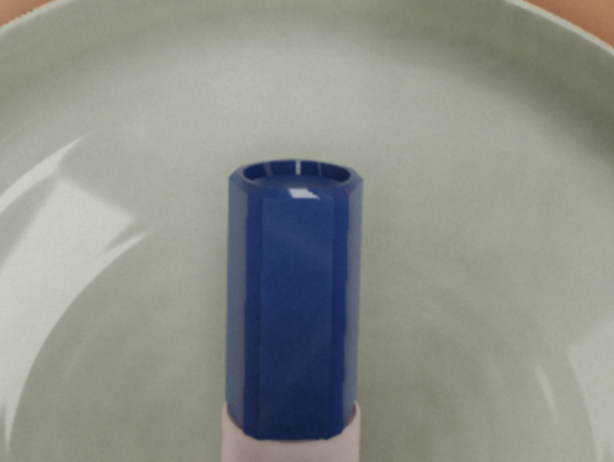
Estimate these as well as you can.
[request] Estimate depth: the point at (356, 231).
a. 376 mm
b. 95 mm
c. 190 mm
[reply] b
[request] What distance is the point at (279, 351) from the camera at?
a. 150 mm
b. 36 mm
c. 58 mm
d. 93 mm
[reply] d
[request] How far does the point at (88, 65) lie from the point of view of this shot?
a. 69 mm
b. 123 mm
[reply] b
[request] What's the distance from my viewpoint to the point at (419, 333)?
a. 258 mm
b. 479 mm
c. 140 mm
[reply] c
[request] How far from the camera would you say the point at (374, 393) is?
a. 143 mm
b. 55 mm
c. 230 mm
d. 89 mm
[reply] a
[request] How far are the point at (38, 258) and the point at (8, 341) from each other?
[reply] 16 mm
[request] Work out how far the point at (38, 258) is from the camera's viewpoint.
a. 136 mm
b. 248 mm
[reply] a
